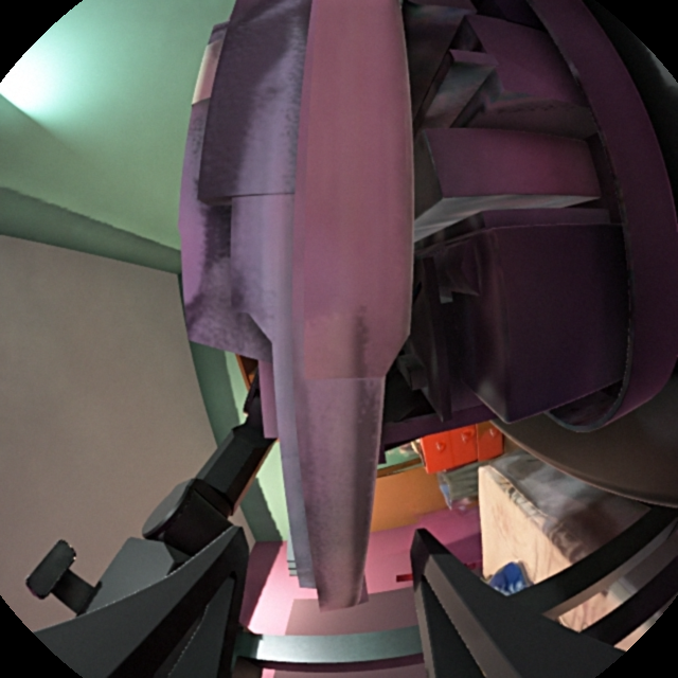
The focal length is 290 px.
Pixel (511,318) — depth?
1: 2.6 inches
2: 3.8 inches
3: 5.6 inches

1

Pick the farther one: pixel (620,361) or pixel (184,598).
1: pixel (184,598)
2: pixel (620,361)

2

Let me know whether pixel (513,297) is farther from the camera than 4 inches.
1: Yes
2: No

2

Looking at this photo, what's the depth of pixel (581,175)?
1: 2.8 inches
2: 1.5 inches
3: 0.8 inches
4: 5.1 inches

1

